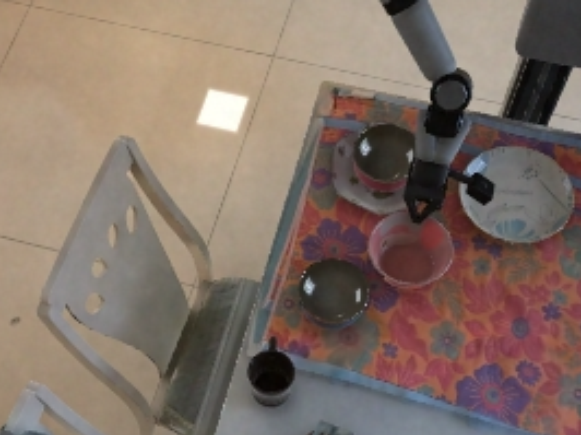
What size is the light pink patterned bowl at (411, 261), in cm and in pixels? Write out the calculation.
Physical size ≈ 14.3 cm
Edges: (369, 250), (453, 250)
Size in the image = 453 - 369 = 84 px
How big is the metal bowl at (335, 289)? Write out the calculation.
Physical size ≈ 12.2 cm
Edges: (308, 267), (357, 317)
Size in the image = √((357 - 308)² + (317 - 267)²) = 70 px
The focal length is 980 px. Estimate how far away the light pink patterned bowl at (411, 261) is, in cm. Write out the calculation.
Distance from the camera = focal length · physical size / size in the image = 980 · 14.3 / 84 = 166.8 cm
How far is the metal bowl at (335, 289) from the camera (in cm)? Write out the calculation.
Distance from the camera = focal length · physical size / size in the image = 980 · 12.2 / 70 = 170.8 cm
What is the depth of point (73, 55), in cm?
295.7
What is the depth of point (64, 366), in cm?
254.2
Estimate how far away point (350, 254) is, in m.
1.77
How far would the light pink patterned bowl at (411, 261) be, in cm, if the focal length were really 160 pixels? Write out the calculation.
Distance from the camera = focal length · physical size / size in the image = 160 · 14.3 / 84 = 27.2 cm
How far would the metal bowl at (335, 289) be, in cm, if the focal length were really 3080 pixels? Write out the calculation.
Distance from the camera = focal length · physical size / size in the image = 3080 · 12.2 / 70 = 536.8 cm
